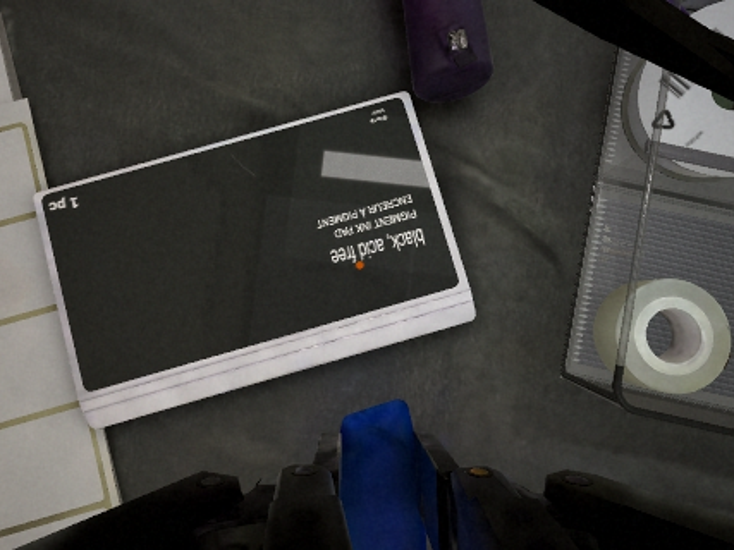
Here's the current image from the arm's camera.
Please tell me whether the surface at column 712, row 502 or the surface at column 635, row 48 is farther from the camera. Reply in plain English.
The surface at column 712, row 502 is deeper.
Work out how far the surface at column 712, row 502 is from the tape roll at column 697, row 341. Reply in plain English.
Just about 8.5 cm.
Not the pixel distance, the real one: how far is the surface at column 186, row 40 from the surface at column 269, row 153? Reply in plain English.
Around 8.9 cm, point to point.
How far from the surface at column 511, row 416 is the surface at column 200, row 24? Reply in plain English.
My estimate is 27.1 cm.
